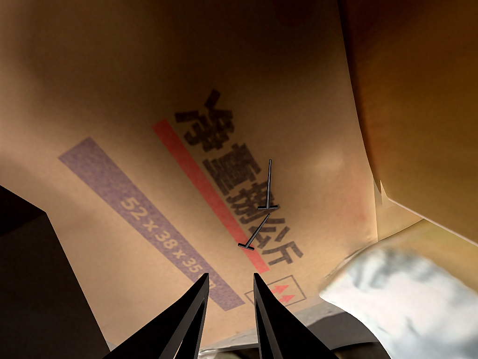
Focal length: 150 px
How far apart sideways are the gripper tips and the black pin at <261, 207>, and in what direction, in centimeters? About 3.7cm right.
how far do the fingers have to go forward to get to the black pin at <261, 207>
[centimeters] Approx. 10.5cm.
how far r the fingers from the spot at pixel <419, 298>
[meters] Looks like 0.253m.
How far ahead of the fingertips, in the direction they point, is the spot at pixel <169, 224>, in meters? I'd say 0.109m.
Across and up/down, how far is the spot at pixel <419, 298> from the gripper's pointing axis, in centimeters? Move 23.0cm right and 8.5cm down.
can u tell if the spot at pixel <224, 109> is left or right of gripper That's left.
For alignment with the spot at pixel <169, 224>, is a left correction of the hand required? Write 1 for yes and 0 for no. 1
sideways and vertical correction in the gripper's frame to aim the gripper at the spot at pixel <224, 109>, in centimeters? You'd move 1.1cm left and 13.9cm up.
